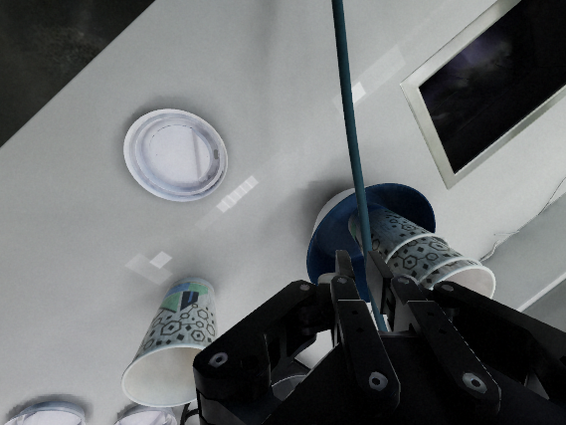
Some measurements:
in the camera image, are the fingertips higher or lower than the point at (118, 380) Higher
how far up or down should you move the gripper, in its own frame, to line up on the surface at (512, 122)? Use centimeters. 11.2 cm up
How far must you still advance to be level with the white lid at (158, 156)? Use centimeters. 11.2 cm
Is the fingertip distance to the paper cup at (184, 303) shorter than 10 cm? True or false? False
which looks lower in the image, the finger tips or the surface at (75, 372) The surface at (75, 372)
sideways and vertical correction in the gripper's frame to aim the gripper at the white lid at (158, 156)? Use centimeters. 19.0 cm to the left, 6.6 cm up
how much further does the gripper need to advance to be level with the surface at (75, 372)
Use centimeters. 12.8 cm
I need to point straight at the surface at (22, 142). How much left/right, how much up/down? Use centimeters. 29.2 cm to the left, 8.0 cm up
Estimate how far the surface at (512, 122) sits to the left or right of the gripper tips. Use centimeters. 27.5 cm to the right
